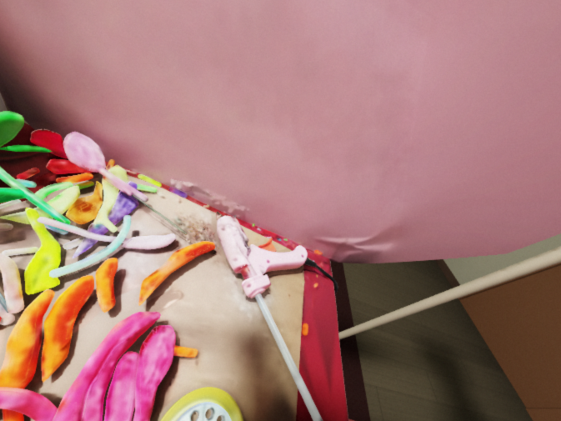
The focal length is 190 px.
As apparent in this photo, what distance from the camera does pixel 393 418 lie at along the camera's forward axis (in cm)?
87.7

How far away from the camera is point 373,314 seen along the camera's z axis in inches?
49.95

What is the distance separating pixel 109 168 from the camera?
0.223 metres

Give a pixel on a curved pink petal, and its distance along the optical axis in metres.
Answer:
[27, 400], 0.094 metres

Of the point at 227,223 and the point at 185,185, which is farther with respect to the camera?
the point at 185,185

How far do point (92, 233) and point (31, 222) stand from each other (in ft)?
0.130

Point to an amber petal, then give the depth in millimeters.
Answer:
(89,207), 190 millimeters

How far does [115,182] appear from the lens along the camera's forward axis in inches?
8.28

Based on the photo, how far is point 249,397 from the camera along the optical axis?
15.3 centimetres

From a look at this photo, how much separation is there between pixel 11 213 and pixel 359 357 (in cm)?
136.1

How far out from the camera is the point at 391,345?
1.163 metres

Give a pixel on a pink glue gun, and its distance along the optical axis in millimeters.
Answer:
[237, 258], 212 millimeters

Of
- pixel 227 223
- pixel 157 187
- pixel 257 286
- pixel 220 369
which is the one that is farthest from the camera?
pixel 157 187

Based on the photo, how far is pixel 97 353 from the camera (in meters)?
0.115

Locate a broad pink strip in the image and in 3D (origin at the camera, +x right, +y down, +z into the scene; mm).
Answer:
[145, 382], at (-91, 116, 118)

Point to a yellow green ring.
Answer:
(207,394)

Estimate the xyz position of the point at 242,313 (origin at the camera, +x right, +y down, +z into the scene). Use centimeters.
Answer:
(-4.2, 11.4, 19.6)

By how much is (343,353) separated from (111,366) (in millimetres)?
1182

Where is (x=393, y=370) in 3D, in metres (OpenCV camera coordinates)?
(0.648, 0.935, 1.051)

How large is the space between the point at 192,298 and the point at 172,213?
11.5 cm

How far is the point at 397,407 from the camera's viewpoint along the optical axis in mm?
919

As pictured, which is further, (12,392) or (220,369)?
(220,369)

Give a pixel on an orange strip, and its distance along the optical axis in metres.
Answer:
[57,314], 0.125 metres
